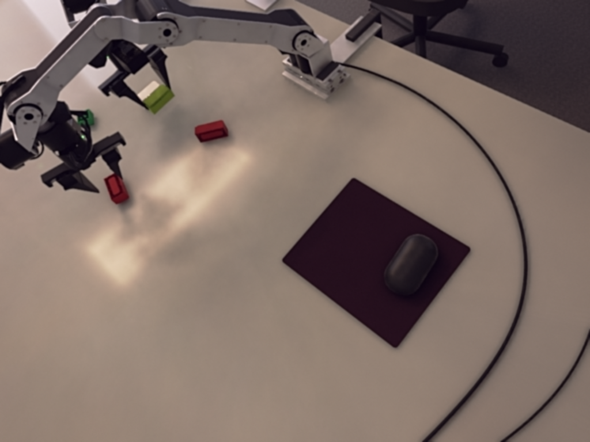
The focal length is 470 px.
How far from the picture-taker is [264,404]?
74.7 centimetres

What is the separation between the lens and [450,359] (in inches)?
28.18

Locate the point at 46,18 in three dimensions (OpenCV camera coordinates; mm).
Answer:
(-714, -583, 1363)

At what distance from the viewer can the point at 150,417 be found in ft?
2.553

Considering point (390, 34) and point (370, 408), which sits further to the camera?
point (390, 34)

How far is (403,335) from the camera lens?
74.4cm

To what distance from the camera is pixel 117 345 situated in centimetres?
85.0

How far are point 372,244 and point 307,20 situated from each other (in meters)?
0.600

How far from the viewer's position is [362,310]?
2.545ft

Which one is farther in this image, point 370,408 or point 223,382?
point 223,382

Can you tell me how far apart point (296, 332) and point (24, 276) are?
585mm

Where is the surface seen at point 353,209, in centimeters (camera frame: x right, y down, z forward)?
(10.6, -2.1, 86.2)

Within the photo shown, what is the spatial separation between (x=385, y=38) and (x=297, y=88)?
3.893 ft

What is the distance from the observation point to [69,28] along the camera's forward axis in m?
1.315

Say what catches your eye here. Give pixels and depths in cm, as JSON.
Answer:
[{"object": "mouse", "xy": [412, 271], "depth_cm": 75.0}, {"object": "lime green toy brick", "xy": [157, 103], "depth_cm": 103.4}, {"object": "red toy brick", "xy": [116, 185], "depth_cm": 98.8}]

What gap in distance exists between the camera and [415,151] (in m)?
0.892

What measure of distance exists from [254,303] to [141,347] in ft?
0.711

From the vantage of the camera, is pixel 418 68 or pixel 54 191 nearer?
pixel 418 68
